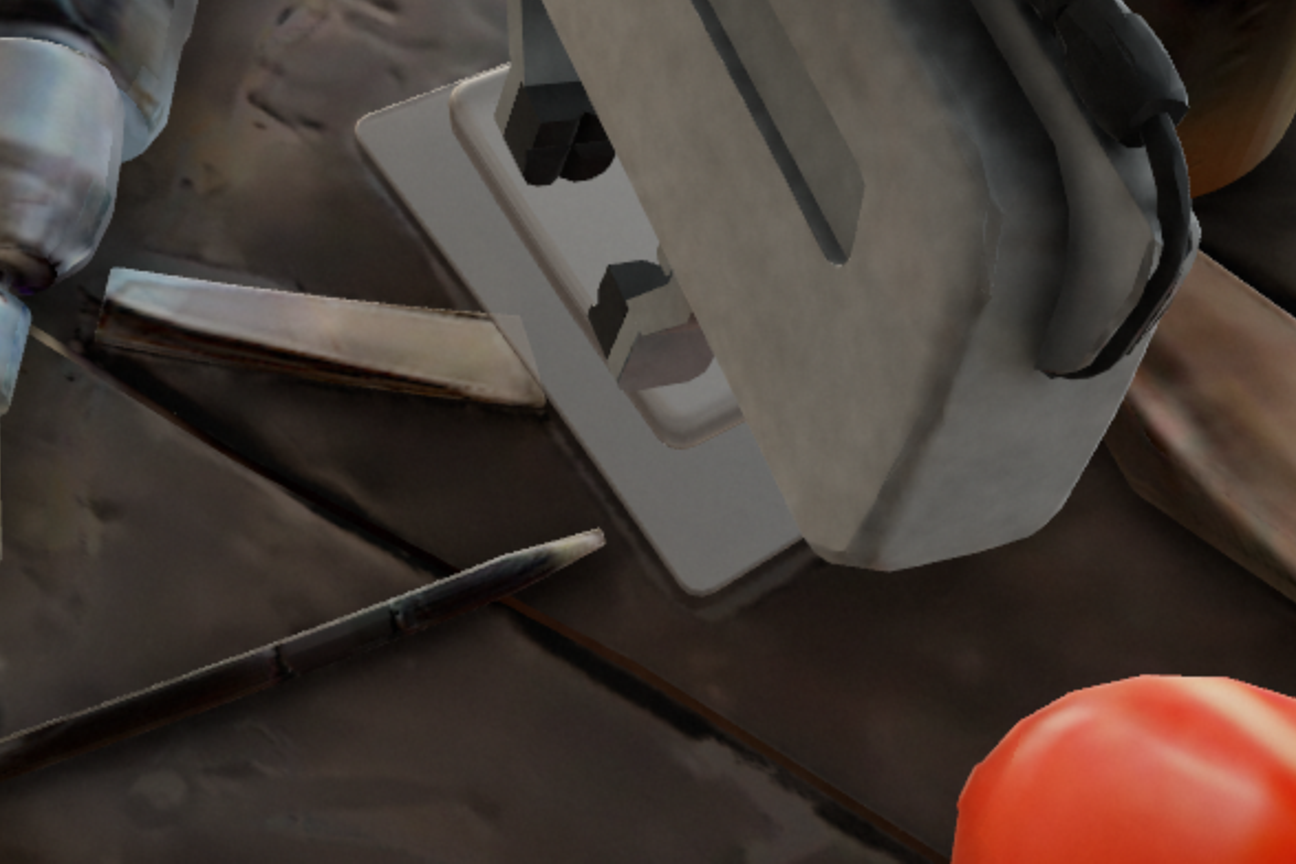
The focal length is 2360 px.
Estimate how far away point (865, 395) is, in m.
0.310
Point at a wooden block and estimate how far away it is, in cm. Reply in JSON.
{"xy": [1250, 459], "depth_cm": 50.6}
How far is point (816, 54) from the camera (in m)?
0.307
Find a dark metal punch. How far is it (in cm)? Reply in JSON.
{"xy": [549, 560], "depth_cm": 49.7}
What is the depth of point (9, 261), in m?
0.492
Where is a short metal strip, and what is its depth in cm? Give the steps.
Position in the image: (281, 331)
Edges: (101, 310), (522, 363)
Apparent span = √((522 − 101)² + (363 − 310)²) = 424 px
Real span ≈ 9.4 cm
Depth = focal length × real span ÷ apparent span = 2360 × 9.4 ÷ 424 = 52.3 cm
